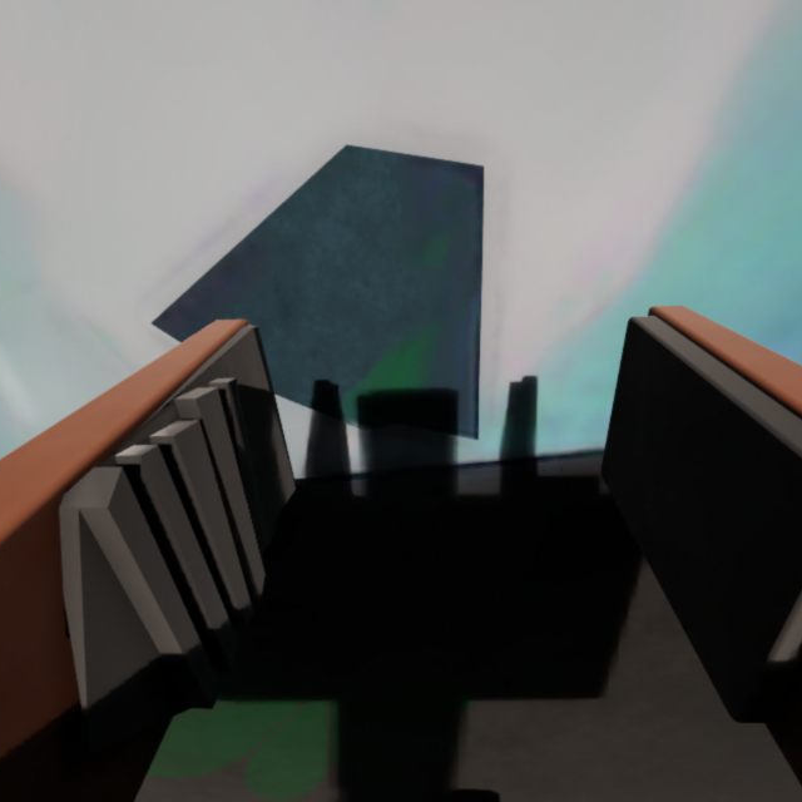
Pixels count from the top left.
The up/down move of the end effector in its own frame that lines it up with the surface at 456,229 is 1.6 cm up.
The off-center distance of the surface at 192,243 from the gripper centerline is 6.3 cm left.
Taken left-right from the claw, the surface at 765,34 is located 6.7 cm right.
